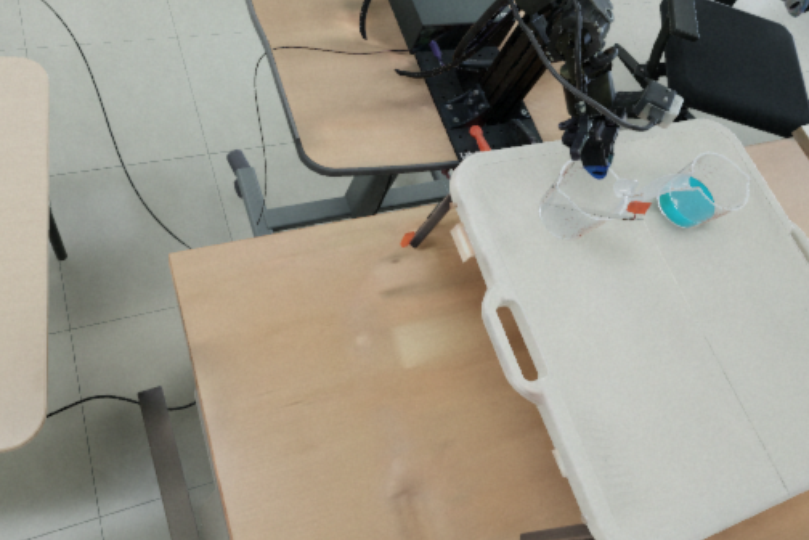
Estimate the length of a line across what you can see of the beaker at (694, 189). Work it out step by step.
Actual size ≈ 8.2 cm
Opposite edges: (682, 168), (711, 220)
Size in the image = √((711 - 682)² + (220 - 168)²) = 60 px
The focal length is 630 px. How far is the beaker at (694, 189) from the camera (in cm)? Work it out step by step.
Distance = focal length × actual size / size in the image = 630 × 8.2 / 60 = 86.1 cm
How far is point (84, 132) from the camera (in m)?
1.846
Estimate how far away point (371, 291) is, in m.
1.015
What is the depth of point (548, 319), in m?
0.812
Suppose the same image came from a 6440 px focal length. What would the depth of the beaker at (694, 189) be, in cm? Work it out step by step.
Distance = focal length × actual size / size in the image = 6440 × 8.2 / 60 = 880.1 cm
